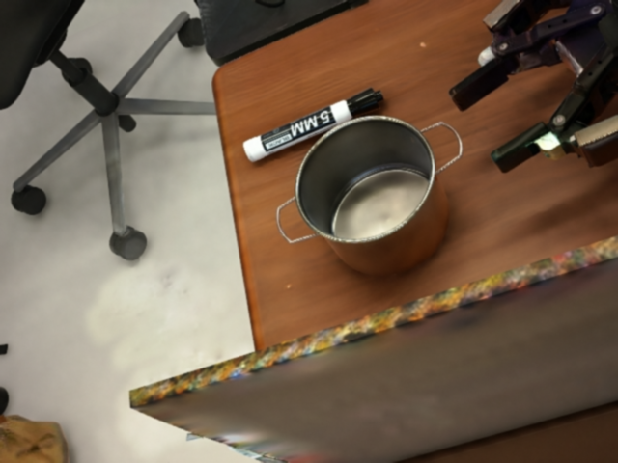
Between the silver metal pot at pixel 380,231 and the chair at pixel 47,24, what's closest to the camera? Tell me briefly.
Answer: Looks like the silver metal pot.
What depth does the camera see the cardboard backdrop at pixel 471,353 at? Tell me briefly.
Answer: The cardboard backdrop at pixel 471,353 sits about 34.4 cm away.
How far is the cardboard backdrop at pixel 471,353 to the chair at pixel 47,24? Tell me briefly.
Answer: About 109.7 cm apart.
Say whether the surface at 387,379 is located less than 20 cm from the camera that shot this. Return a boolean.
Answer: false
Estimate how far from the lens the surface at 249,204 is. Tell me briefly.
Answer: About 56.6 cm.
